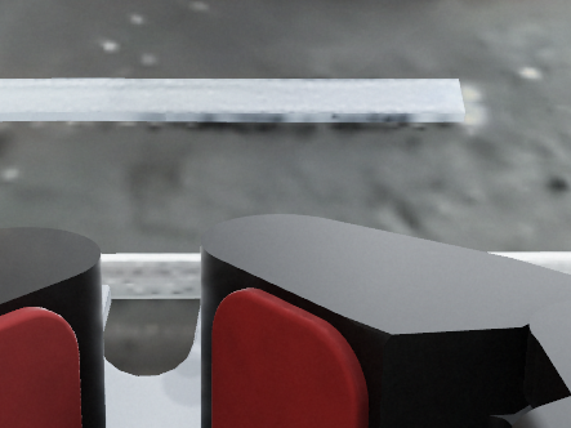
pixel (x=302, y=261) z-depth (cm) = 16
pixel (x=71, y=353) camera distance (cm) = 16
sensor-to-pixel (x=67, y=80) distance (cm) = 29
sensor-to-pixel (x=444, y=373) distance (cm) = 14
